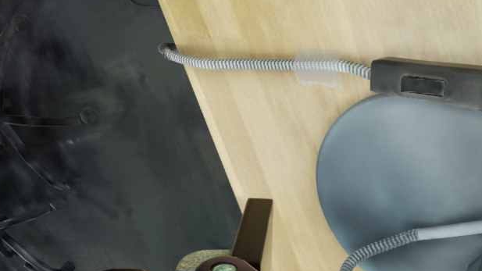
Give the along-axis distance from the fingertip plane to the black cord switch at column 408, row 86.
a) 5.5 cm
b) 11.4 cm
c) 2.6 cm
b
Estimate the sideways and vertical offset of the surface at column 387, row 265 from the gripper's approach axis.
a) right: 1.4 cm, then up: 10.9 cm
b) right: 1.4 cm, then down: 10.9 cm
b
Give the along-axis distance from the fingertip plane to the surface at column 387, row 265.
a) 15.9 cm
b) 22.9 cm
a
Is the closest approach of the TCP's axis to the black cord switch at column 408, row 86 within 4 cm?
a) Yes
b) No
a
